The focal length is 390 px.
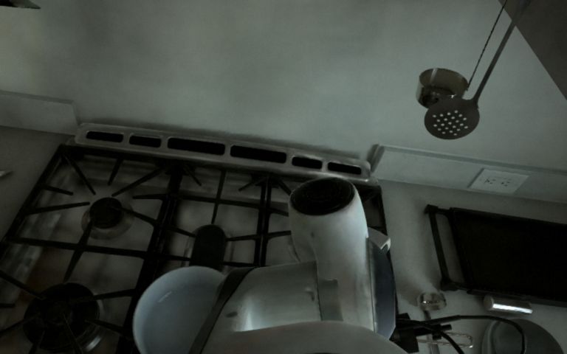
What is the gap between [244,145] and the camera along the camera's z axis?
94.5cm

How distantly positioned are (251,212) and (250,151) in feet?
0.48

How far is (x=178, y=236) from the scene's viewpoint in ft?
2.87

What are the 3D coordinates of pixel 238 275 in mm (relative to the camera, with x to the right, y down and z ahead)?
(-46, 100, 395)

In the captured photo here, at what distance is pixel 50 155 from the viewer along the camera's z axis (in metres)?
0.94

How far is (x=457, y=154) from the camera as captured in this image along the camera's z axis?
991mm

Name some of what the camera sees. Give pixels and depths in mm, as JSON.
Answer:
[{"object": "silver metal cylinder", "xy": [505, 304], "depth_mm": 813}, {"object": "black griddle tray", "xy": [514, 260], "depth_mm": 893}, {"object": "hanging slotted spoon", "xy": [466, 109], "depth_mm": 584}, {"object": "long metal utensil", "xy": [423, 299], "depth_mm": 776}, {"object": "hanging steel ladle", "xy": [447, 80], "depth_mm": 651}]

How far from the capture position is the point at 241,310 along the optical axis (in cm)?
33.5

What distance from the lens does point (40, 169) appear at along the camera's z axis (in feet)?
2.99

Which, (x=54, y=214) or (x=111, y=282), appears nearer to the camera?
(x=111, y=282)

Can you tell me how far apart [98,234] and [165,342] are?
0.32 metres

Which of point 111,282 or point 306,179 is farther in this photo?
point 306,179

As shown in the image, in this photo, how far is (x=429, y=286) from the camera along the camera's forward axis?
33.36 inches

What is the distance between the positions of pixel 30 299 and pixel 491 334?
89.2 centimetres

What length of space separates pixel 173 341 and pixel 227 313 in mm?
404

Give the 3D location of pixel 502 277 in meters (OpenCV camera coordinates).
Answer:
(0.480, 0.221, 0.859)

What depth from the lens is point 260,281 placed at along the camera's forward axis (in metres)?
0.38
